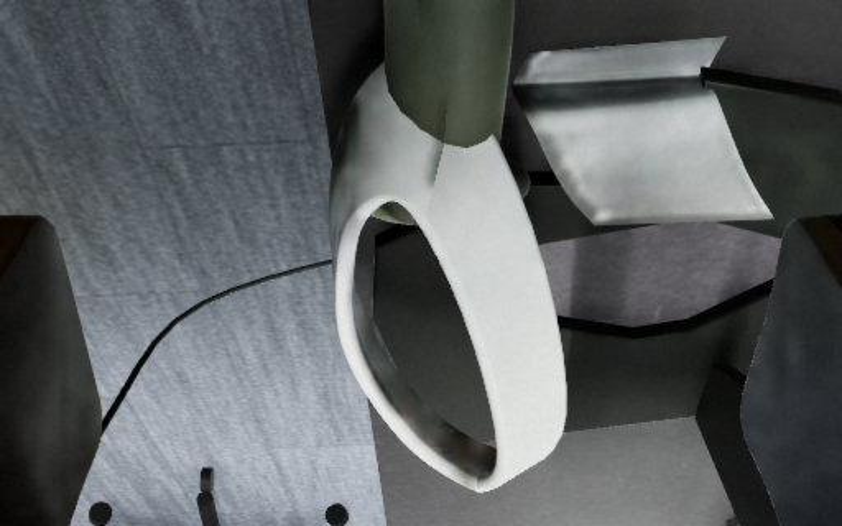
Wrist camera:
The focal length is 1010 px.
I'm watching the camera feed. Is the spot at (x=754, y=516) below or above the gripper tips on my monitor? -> Below
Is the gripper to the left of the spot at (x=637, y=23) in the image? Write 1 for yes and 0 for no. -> 1
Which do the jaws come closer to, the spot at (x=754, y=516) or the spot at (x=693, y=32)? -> The spot at (x=693, y=32)
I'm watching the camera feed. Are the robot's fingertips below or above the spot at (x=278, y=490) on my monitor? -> Above
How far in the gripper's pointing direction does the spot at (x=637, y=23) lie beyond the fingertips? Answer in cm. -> About 13.2 cm
